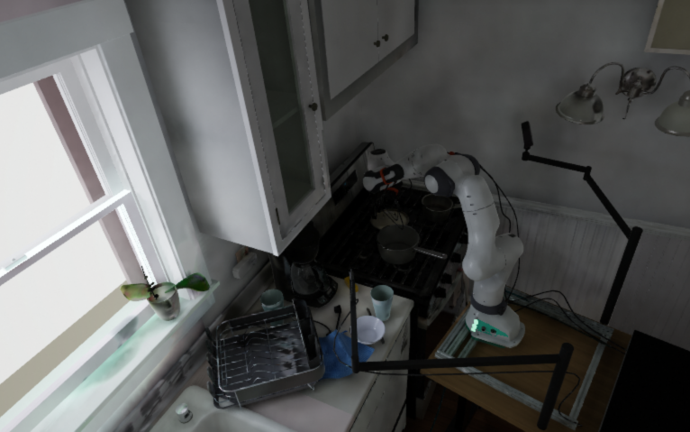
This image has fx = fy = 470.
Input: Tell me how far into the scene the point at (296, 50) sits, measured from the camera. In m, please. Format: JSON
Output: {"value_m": 1.37}
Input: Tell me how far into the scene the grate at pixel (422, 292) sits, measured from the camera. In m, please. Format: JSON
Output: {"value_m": 1.93}
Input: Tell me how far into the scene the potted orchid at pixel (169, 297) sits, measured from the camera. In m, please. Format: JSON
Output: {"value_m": 1.55}
